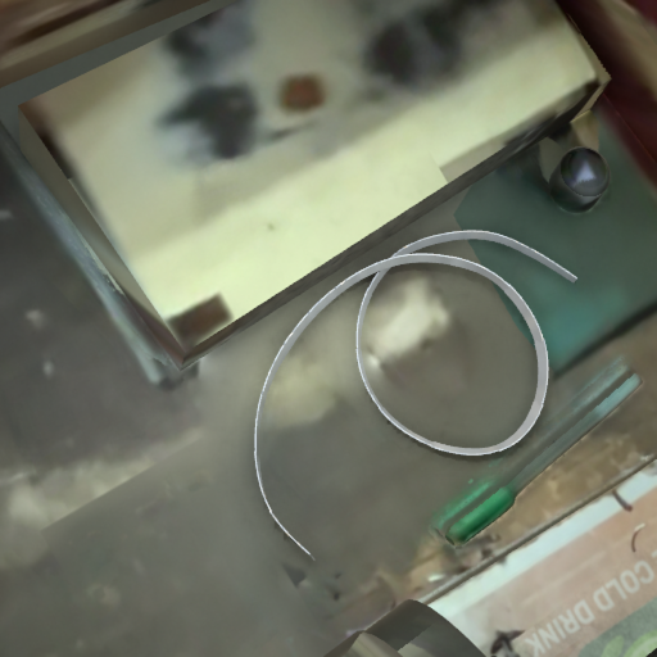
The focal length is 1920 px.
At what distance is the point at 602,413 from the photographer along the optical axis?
1088 mm

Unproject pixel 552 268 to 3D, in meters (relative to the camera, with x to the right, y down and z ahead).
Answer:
(0.130, -0.035, 1.116)

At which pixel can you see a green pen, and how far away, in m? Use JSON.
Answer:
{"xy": [547, 460], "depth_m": 1.074}

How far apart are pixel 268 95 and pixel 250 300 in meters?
0.117

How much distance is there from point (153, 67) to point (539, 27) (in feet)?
0.748

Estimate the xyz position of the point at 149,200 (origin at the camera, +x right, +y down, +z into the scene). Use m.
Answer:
(-0.098, -0.070, 1.044)

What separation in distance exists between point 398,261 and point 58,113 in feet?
0.678

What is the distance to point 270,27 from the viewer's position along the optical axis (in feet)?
3.530

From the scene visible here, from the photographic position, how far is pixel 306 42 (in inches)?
42.48

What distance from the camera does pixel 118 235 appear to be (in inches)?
40.84

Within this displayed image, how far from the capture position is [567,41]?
1114 mm

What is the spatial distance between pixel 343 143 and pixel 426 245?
0.083 m

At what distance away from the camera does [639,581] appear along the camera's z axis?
3.500 feet

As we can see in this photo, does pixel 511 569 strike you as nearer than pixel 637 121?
Yes

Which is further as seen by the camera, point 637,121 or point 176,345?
point 637,121

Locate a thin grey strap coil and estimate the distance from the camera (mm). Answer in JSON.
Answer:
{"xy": [406, 252], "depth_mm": 1104}

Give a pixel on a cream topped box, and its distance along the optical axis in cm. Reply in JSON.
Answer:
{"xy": [221, 116], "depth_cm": 106.1}

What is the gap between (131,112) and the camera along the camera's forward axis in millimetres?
1050

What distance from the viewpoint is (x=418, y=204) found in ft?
3.553
